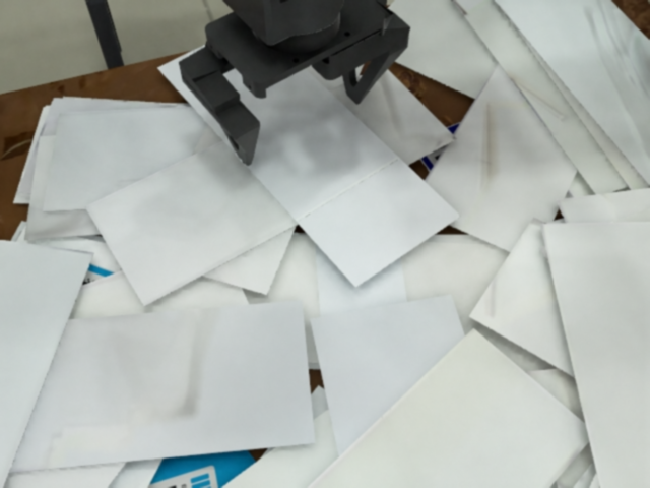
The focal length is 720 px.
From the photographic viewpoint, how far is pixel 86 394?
443 millimetres

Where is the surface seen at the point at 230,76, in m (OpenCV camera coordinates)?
(-0.078, -0.137, 0.588)

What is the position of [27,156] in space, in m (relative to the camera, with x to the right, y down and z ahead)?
(-0.231, -0.068, 0.559)

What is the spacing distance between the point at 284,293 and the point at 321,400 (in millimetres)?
81

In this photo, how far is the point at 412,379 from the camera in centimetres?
45.3

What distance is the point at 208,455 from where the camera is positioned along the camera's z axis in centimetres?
43.4

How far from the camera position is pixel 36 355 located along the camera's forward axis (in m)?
0.455

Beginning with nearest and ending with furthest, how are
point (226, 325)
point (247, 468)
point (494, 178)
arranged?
point (247, 468)
point (226, 325)
point (494, 178)

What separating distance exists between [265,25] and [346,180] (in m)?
0.151

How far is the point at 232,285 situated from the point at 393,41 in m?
0.198

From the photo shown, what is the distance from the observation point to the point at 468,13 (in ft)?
2.105

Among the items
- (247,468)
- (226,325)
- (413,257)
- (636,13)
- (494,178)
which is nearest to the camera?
(247,468)

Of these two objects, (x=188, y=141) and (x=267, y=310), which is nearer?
(x=267, y=310)

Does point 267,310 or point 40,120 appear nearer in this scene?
point 267,310

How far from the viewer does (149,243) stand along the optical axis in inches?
19.76

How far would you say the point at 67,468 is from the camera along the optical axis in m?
0.421

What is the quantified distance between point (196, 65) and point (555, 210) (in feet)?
0.901

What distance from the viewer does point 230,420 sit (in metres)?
0.435

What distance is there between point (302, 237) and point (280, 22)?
0.529 feet

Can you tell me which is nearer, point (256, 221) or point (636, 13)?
point (256, 221)

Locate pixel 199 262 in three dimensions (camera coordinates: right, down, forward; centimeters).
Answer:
(-8.6, 1.3, 49.4)

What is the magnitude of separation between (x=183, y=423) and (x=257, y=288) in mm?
102

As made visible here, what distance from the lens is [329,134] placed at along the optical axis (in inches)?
21.84
